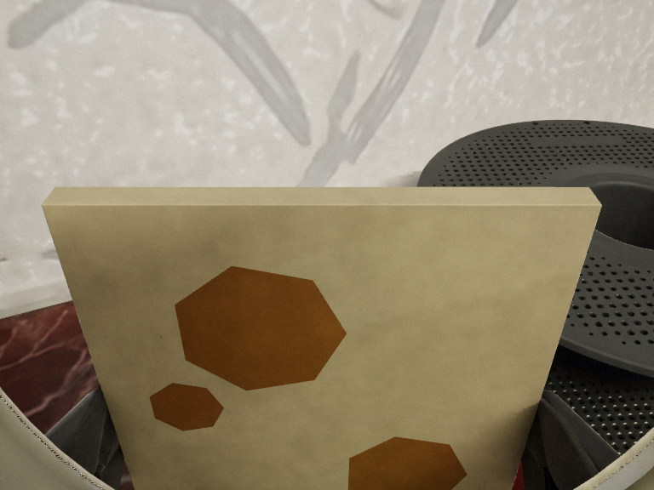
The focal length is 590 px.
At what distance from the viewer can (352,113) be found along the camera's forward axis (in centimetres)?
38.2

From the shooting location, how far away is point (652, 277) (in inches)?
8.86

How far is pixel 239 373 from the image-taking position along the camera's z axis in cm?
9.9

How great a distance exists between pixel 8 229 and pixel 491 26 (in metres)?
0.323

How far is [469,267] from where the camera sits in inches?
3.40

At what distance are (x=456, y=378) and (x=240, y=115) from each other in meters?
0.278

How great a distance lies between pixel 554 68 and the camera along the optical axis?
43.7 centimetres

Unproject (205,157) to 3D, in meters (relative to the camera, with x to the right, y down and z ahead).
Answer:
(-0.072, -0.052, 0.354)

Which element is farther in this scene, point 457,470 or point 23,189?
point 23,189

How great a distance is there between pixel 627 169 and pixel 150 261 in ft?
0.902

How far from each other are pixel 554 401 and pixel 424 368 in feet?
0.080

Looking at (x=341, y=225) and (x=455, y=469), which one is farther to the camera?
(x=455, y=469)

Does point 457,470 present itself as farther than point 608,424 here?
No

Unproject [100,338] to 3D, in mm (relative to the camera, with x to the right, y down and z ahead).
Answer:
(-36, 15, 95)

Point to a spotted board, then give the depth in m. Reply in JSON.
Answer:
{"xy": [278, 321], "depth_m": 0.093}

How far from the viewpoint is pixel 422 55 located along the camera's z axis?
1.256 ft

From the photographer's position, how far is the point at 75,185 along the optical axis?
0.329m

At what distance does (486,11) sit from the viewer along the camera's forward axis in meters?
0.387
